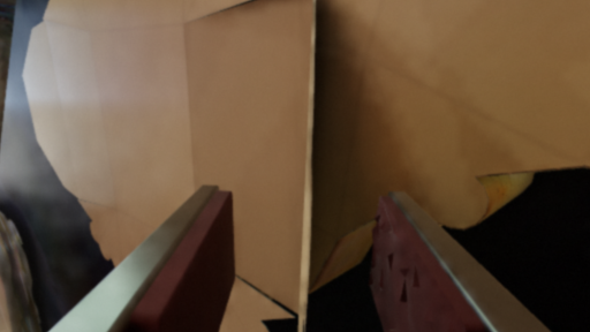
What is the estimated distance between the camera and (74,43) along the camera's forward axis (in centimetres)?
25.6

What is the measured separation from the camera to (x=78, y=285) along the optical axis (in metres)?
0.430

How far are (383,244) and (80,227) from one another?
1.368 ft

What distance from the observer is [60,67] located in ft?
0.918

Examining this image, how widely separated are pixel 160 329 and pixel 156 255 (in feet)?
0.042

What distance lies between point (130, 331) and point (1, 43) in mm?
638

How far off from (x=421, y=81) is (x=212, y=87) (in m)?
0.094

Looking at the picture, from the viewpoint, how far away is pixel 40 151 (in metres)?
0.421

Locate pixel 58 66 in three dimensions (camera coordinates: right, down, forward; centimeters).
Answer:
(-17.3, -6.9, 28.2)

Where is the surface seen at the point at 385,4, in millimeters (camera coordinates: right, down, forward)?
(29, -50, 125)

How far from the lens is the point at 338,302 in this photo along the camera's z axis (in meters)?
0.198

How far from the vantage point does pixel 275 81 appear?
15.0 centimetres

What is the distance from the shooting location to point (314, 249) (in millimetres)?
155

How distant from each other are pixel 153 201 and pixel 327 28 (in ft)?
0.492

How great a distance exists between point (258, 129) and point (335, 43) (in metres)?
0.047

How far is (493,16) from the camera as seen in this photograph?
107mm

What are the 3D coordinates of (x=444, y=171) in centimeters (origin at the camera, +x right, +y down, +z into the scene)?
(4.8, 0.3, 11.8)

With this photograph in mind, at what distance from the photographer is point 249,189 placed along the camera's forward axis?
169 mm
